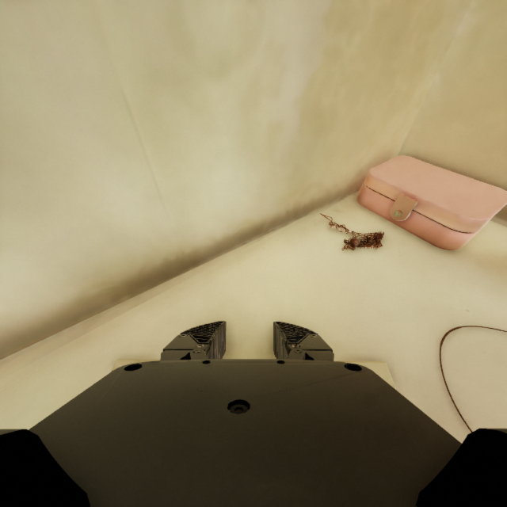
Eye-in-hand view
- What's the range from the camera to the spot at pixel (325,120)?
- Around 236mm.
- What's the left-right, up-down, front-back correction to get the jaws on the pink jewelry box at (409,199)?
- That's 212mm right, 153mm up and 80mm forward.
- In this image, is the spot at pixel (498,27) less than 300mm from the tips of the fingers? (Y/N)
- N
